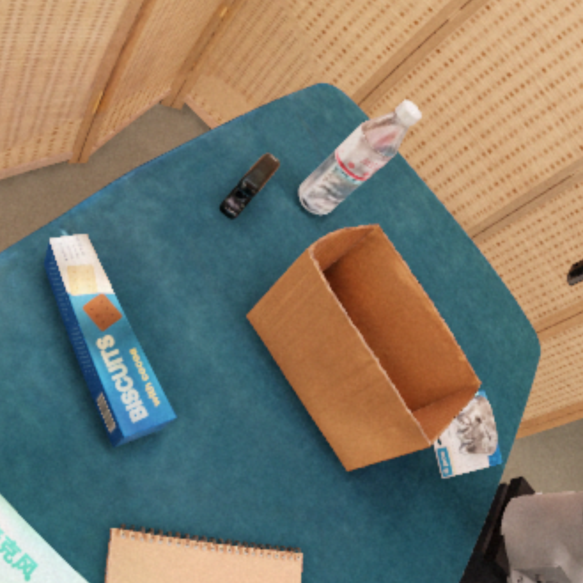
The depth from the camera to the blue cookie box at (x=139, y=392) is 47.2 cm.
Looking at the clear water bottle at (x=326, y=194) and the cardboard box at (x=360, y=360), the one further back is the clear water bottle.
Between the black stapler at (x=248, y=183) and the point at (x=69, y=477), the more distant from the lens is the black stapler at (x=248, y=183).
